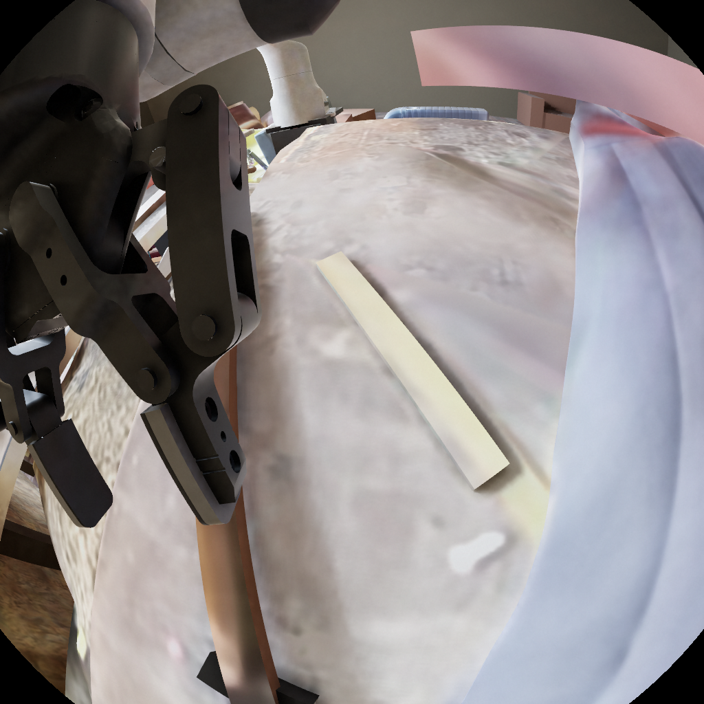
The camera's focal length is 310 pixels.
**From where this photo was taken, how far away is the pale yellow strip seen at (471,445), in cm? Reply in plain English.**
Roughly 13.5 cm.

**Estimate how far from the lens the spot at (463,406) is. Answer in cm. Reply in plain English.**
It's roughly 14.6 cm from the lens.

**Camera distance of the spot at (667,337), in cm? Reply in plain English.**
Close to 9.4 cm.

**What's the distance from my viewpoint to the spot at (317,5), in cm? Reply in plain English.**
9.6 cm, roughly.

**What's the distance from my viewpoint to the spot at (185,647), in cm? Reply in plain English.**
9.5 cm or so.

